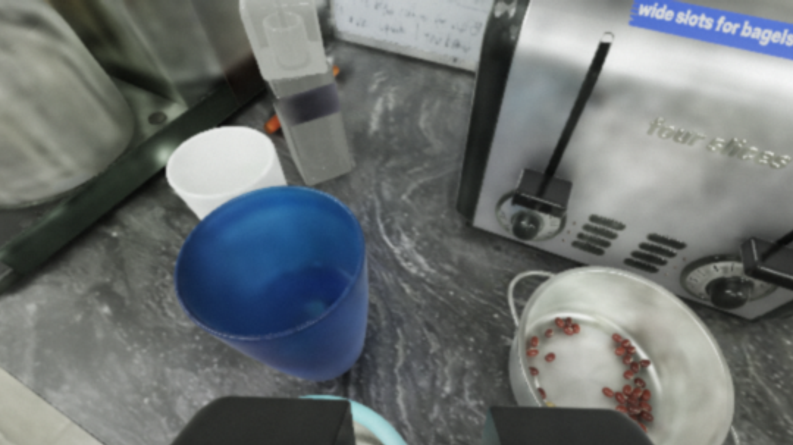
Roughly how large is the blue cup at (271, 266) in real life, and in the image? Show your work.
Actual size ≈ 9.4 cm
Edge pixels: (194, 227), (366, 314)
Apparent size = √((366 - 194)² + (314 - 227)²) = 193 px
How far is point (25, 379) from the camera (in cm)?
24.9
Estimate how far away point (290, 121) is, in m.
0.288
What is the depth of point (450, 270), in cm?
30.4
